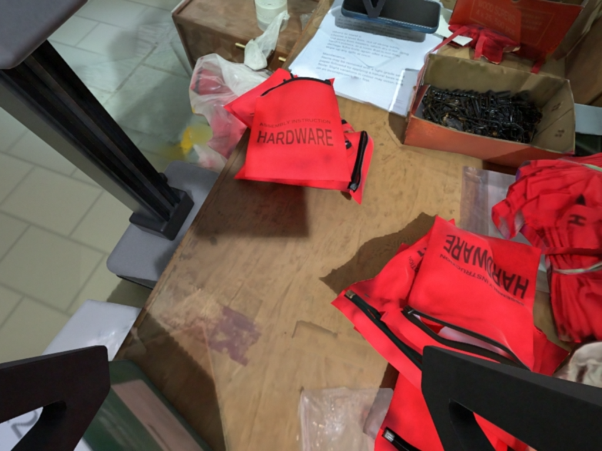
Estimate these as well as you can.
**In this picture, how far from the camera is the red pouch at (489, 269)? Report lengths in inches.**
11.4 in.

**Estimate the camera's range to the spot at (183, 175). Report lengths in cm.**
103.8 cm.

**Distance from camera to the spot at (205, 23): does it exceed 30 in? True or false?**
True.

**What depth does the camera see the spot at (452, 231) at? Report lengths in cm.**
31.4 cm.

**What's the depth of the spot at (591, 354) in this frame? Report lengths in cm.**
27.9 cm.

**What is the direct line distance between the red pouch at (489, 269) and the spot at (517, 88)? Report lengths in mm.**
320 mm.

